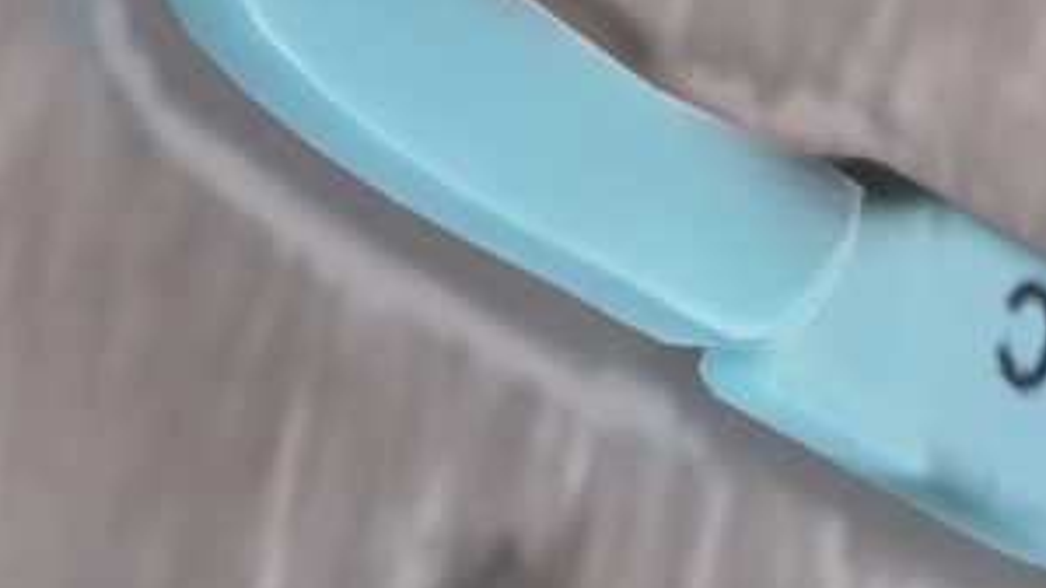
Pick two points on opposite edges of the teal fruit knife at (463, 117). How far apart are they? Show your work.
True span ≈ 1.6 cm
Endpoints: (405, 205), (538, 6)
Span in the image = √((538 - 405)² + (205 - 6)²) = 239 px
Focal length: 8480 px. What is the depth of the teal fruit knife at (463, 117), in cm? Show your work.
Distance from the camera = focal length × true span / span in the image = 8480 × 1.6 / 239 = 56.8 cm
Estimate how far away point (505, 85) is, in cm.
57.1
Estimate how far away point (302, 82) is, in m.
0.557
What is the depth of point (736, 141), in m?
0.589
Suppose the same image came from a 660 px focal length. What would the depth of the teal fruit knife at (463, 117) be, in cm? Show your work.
Distance from the camera = focal length × true span / span in the image = 660 × 1.6 / 239 = 4.4 cm
